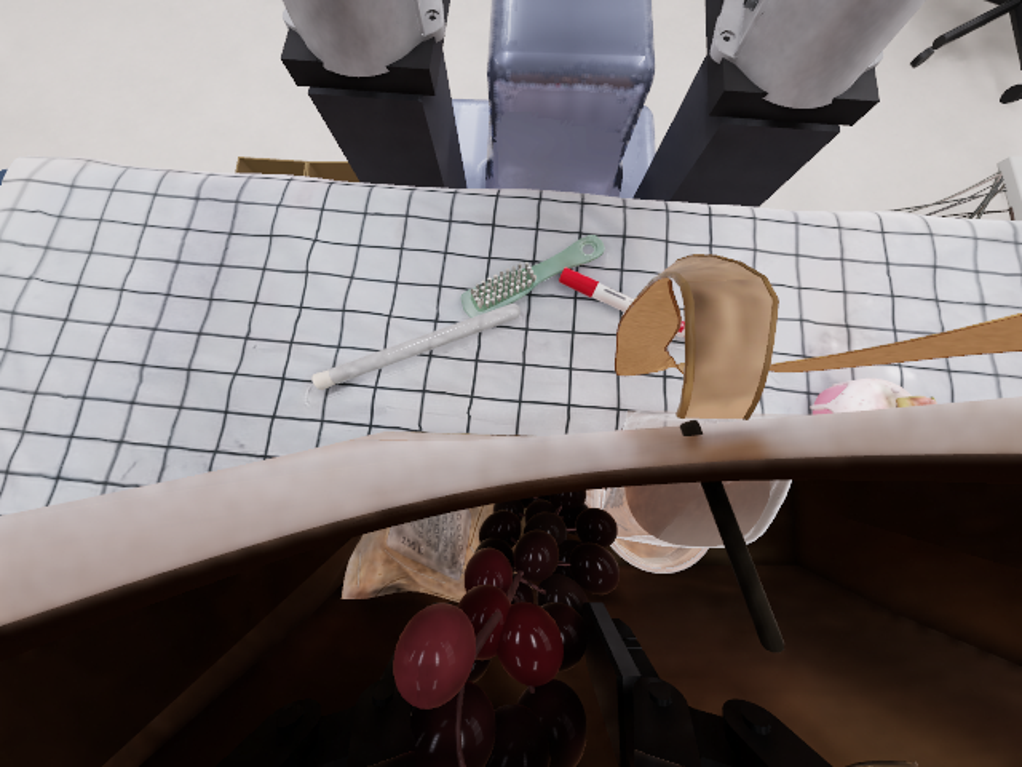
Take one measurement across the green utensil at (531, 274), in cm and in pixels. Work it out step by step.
Actual span ≈ 16.5 cm
Opposite edges: (463, 308), (601, 241)
Apparent span = √((601 - 463)² + (308 - 241)²) = 153 px
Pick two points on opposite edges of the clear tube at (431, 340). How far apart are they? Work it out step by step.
Actual span ≈ 19.4 cm
Opposite edges: (330, 377), (520, 308)
Apparent span = √((520 - 330)² + (377 - 308)²) = 202 px
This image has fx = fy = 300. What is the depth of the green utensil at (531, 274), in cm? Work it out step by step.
Depth = focal length × actual span / apparent span = 300 × 16.5 / 153 = 32.4 cm
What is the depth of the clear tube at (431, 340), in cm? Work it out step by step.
Depth = focal length × actual span / apparent span = 300 × 19.4 / 202 = 28.8 cm
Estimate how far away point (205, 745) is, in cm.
11.3
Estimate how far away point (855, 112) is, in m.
0.343
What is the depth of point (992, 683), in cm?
14.4
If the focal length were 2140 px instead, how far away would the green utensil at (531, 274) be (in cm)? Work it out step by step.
Depth = focal length × actual span / apparent span = 2140 × 16.5 / 153 = 230.8 cm
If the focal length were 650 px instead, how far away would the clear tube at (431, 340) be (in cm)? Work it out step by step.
Depth = focal length × actual span / apparent span = 650 × 19.4 / 202 = 62.4 cm
